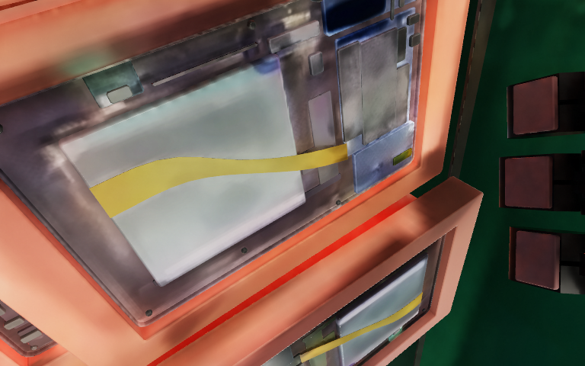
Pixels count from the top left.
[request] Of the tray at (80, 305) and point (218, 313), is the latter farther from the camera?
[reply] Yes
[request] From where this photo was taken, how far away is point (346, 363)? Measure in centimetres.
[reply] 38.3
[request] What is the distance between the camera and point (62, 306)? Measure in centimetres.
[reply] 18.9
